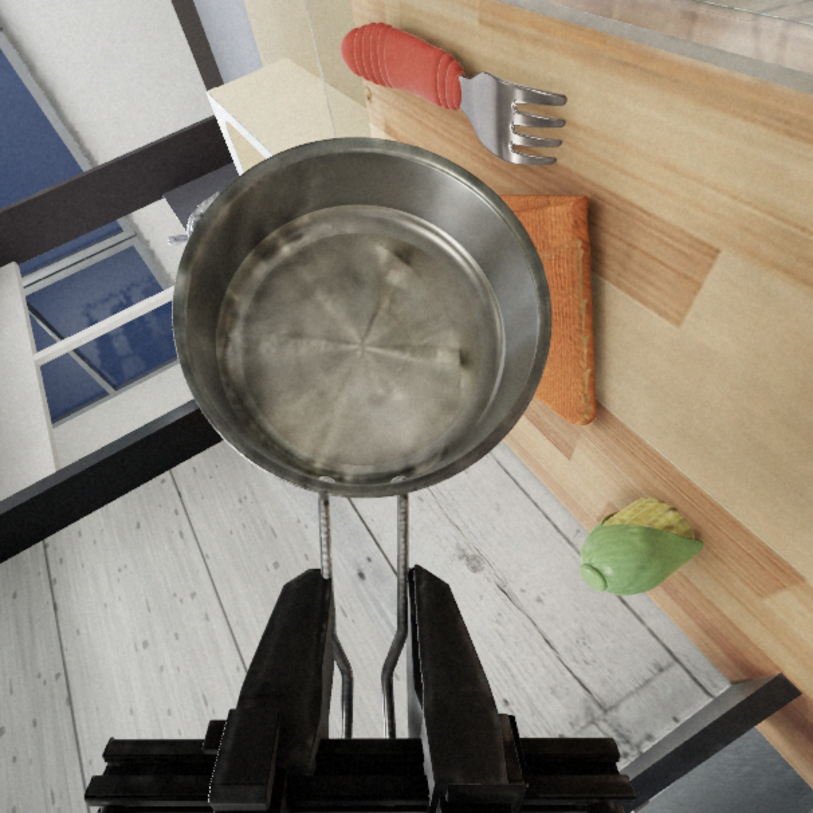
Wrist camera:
[request] What's the approach distance from the fingertips to the fork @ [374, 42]?
[reply] About 194 mm
